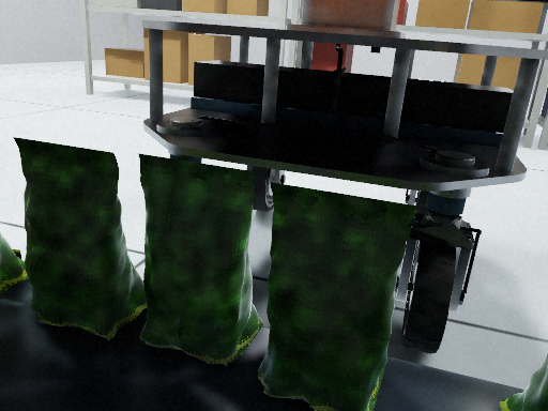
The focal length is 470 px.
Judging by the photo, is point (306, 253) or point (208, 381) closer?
point (306, 253)

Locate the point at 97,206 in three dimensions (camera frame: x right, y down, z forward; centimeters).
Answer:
(-17.5, 0.1, 46.9)

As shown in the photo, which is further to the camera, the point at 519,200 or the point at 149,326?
the point at 519,200

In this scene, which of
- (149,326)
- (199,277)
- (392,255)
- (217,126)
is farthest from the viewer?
(217,126)

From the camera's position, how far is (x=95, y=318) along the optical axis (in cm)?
49.1

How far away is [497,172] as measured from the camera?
1.924ft

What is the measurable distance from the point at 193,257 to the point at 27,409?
189mm

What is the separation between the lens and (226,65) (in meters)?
0.846

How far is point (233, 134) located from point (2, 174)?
88.9cm

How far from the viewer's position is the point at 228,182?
434mm

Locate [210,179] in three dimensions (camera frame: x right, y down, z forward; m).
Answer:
(-0.059, -0.024, 0.439)

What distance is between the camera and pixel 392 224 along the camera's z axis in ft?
1.242

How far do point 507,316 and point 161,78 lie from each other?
0.666 meters

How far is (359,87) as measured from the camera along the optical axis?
789 mm

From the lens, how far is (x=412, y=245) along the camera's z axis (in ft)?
2.029

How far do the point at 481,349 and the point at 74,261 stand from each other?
562mm

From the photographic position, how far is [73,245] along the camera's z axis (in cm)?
47.8
